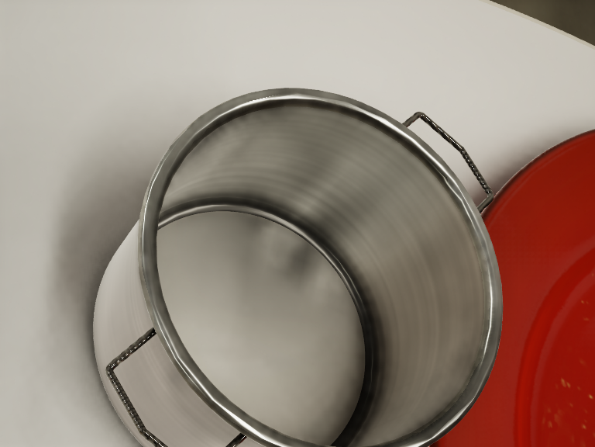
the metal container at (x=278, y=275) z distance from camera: 326 mm.
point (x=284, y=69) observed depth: 359 mm.
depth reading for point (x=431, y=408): 269 mm.
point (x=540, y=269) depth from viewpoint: 350 mm.
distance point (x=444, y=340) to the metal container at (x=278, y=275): 61 mm.
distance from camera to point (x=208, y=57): 349 mm.
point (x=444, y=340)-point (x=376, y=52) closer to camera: Point (x=444, y=340).
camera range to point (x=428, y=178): 287 mm.
